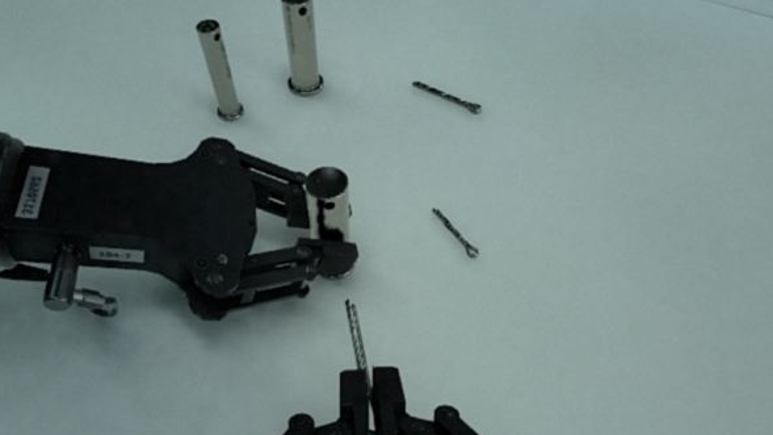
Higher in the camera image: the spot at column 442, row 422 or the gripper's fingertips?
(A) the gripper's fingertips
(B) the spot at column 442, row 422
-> A
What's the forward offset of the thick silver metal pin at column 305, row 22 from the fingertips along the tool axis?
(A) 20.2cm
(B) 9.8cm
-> A
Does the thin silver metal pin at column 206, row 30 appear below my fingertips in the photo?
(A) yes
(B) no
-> B
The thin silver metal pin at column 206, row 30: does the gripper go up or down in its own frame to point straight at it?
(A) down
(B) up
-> B
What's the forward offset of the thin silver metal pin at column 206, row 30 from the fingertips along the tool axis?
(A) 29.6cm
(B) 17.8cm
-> B
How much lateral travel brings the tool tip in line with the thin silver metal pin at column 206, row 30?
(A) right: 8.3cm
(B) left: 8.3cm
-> B
